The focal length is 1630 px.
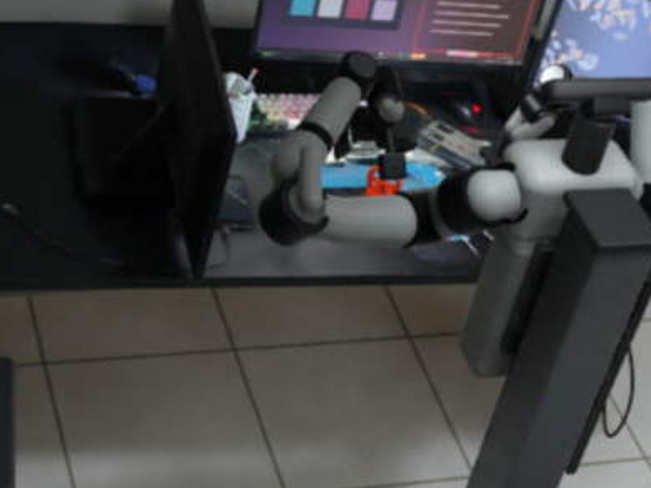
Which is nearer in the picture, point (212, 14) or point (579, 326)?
point (579, 326)

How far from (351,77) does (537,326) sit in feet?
1.547

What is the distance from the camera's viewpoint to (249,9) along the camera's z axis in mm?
3442

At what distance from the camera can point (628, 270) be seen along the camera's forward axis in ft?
7.683

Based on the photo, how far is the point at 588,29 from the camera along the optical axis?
3.092 meters

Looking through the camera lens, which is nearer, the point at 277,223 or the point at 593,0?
the point at 277,223

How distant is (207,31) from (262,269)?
423mm

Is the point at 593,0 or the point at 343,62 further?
the point at 593,0

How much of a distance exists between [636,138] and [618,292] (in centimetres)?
26.2

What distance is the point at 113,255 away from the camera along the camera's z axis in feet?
9.187

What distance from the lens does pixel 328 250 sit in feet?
9.590

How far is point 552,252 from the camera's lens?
8.001ft

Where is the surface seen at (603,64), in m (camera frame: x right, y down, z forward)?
(0.533, -0.344, 3.119)

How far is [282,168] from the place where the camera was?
235.7 cm

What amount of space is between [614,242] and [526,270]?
0.219 meters

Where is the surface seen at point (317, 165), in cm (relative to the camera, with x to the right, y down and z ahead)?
(-1.1, -11.3, 234.6)

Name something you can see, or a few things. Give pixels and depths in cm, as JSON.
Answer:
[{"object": "black computer mouse", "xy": [472, 119], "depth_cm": 329.4}, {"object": "monitor", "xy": [195, 175], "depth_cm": 266.7}]

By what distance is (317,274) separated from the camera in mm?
2868
